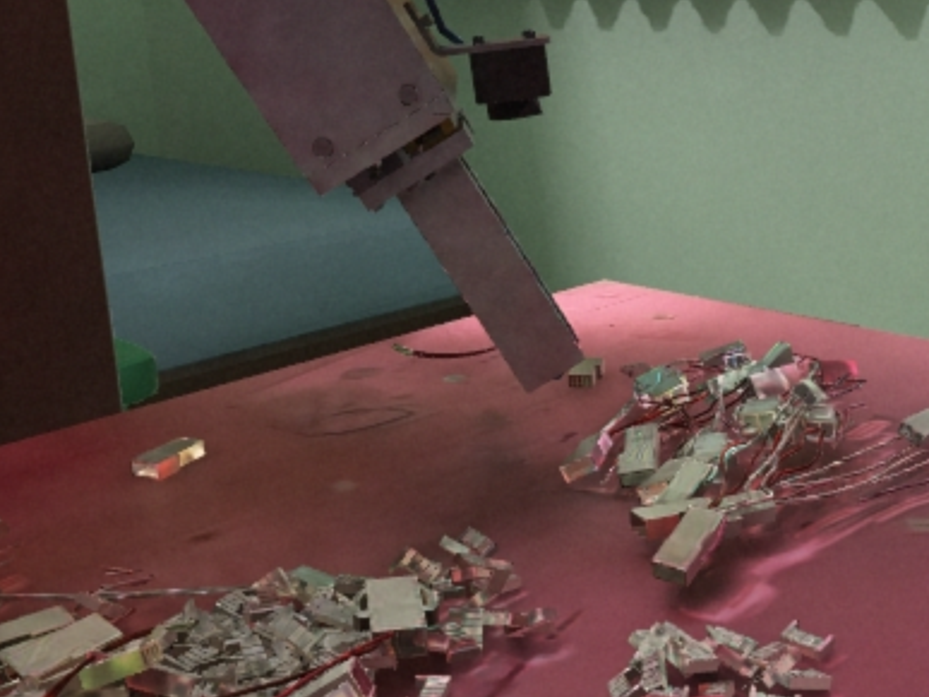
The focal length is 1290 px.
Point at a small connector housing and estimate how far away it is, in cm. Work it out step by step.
Pixel: (183, 455)
Endpoints: (134, 475), (203, 441)
Span in the image = √((203 - 134)² + (475 - 441)²) = 77 px
Actual span ≈ 2.7 cm
Distance = focal length × actual span / span in the image = 1290 × 2.7 / 77 = 45.2 cm
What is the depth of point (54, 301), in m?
0.614
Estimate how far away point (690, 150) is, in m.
2.352
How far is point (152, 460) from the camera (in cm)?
43.5
